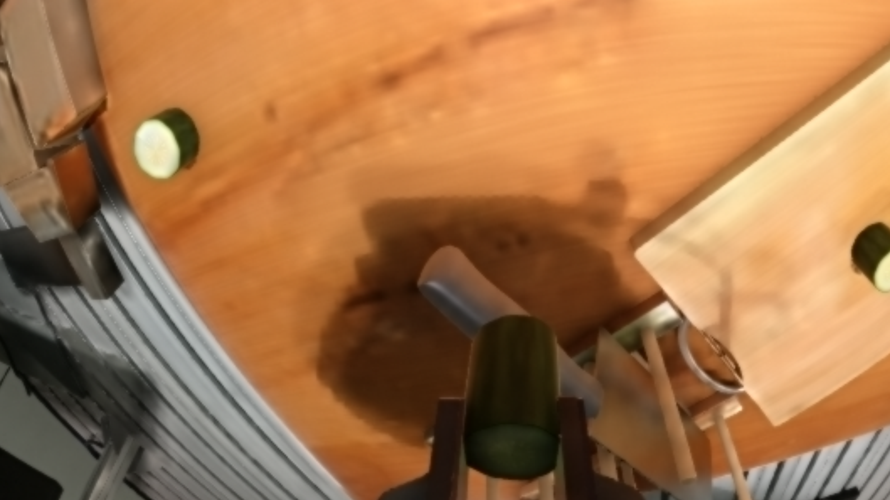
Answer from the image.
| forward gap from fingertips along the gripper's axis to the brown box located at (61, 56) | 11 centimetres |
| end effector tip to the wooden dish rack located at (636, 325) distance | 17 centimetres |
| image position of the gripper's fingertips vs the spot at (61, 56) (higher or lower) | lower |
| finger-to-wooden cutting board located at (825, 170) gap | 21 centimetres |
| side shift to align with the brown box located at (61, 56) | left: 24 centimetres |
